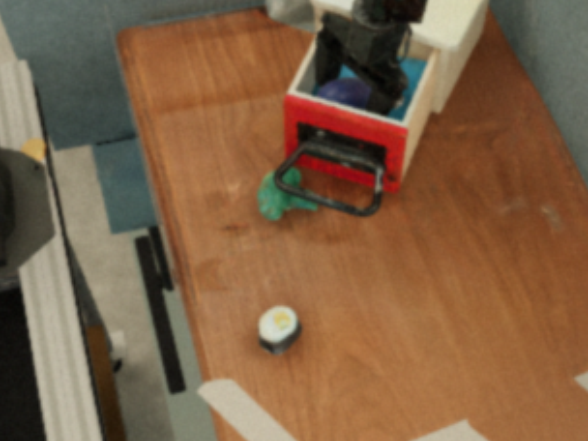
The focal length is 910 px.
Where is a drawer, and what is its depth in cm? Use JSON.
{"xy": [380, 161], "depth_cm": 82.8}
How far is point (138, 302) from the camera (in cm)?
153.7
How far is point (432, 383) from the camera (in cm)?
76.8
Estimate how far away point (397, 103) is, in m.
0.793
